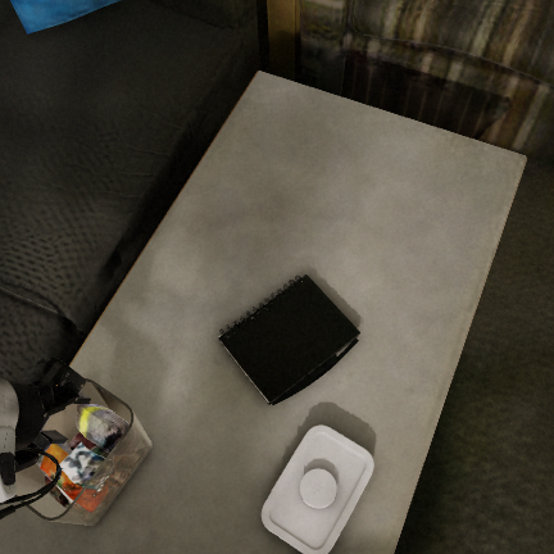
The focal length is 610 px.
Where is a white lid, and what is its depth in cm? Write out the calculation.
Position in the image: (327, 485)
Endpoints: (287, 543), (348, 439)
Apparent size = √((348 - 287)² + (543 - 439)²) = 121 px
Actual size ≈ 16.1 cm
Distance from the camera = focal length · actual size / apparent size = 610 · 16.1 / 121 = 81.2 cm
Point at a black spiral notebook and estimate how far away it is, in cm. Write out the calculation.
Position in the image: (305, 346)
Endpoints: (243, 373), (334, 305)
Apparent size = √((334 - 243)² + (373 - 305)²) = 114 px
Actual size ≈ 18.0 cm
Distance from the camera = focal length · actual size / apparent size = 610 · 18.0 / 114 = 96.3 cm
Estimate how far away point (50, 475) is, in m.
0.785
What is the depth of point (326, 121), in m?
1.176
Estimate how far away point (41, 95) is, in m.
1.289
